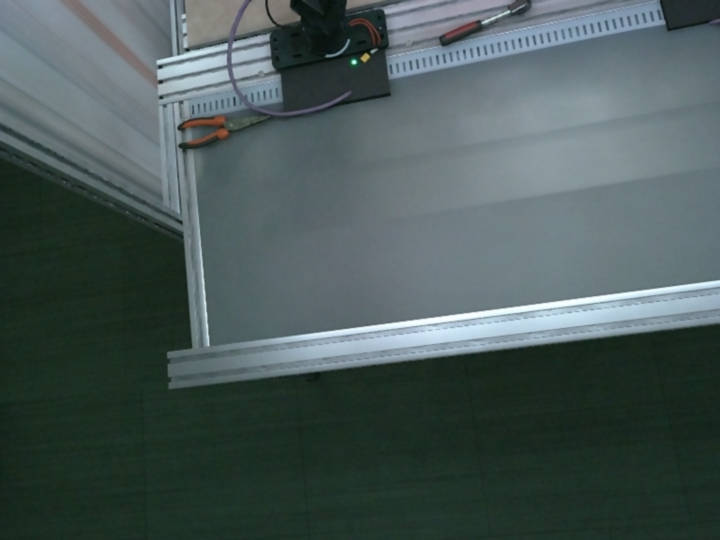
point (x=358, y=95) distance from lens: 92.0 centimeters.
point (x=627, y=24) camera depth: 87.1 centimeters.
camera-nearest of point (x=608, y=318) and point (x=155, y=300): Point (x=608, y=318).
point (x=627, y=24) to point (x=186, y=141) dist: 74.6 centimeters.
